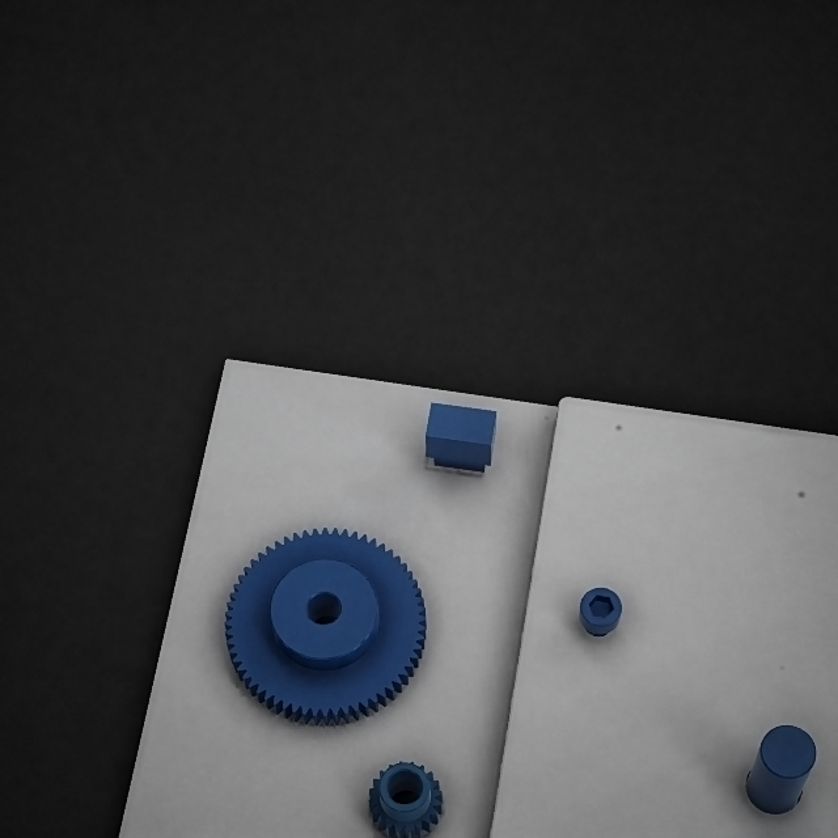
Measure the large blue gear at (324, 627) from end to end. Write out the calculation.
True size ≈ 6.2 cm
Edge pixels: (226, 641), (425, 613)
Size in the image = √((425 - 226)² + (641 - 613)²) = 201 px
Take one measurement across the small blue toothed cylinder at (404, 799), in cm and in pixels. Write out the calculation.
True size ≈ 2.2 cm
Edge pixels: (370, 799), (442, 799)
Size in the image = 442 - 370 = 72 px
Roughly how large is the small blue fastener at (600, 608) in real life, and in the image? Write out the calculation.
True size ≈ 1.5 cm
Edge pixels: (600, 588), (600, 636)
Size in the image = 636 - 588 = 48 px
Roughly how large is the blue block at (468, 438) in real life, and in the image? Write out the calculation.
True size ≈ 2.3 cm
Edge pixels: (425, 433), (494, 442)
Size in the image = √((494 - 425)² + (442 - 433)²) = 70 px
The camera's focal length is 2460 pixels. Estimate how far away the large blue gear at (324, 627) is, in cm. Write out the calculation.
Distance = focal length · true size / size in the image = 2460 · 6.2 / 201 = 75.9 cm
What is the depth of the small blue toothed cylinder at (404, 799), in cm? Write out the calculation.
Distance = focal length · true size / size in the image = 2460 · 2.2 / 72 = 75.2 cm
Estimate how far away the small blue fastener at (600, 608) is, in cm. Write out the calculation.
Distance = focal length · true size / size in the image = 2460 · 1.5 / 48 = 76.9 cm
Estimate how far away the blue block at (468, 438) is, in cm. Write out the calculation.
Distance = focal length · true size / size in the image = 2460 · 2.3 / 70 = 80.8 cm
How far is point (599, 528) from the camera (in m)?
0.775
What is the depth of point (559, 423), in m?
0.790
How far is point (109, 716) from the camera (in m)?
0.772
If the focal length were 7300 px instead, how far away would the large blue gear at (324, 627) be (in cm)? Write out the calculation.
Distance = focal length · true size / size in the image = 7300 · 6.2 / 201 = 225.2 cm
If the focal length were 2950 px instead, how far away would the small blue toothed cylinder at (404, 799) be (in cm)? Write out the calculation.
Distance = focal length · true size / size in the image = 2950 · 2.2 / 72 = 90.1 cm
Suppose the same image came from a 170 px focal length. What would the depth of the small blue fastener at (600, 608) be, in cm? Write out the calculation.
Distance = focal length · true size / size in the image = 170 · 1.5 / 48 = 5.3 cm
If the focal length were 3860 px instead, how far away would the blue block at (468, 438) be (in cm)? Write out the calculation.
Distance = focal length · true size / size in the image = 3860 · 2.3 / 70 = 126.8 cm
